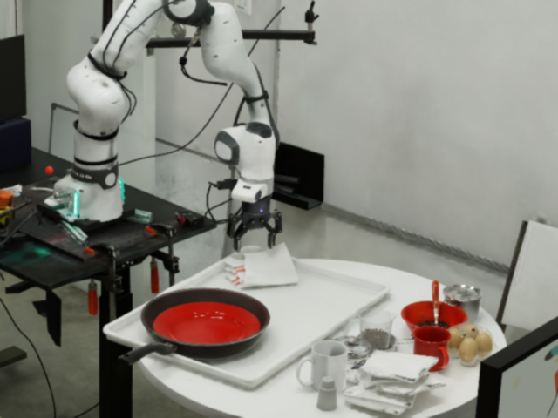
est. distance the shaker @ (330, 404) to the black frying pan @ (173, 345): 41 centimeters
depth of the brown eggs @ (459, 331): 385 centimeters
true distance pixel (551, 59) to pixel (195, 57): 138 centimeters
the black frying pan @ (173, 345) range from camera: 378 centimeters
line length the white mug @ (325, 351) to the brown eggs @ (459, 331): 35 centimeters
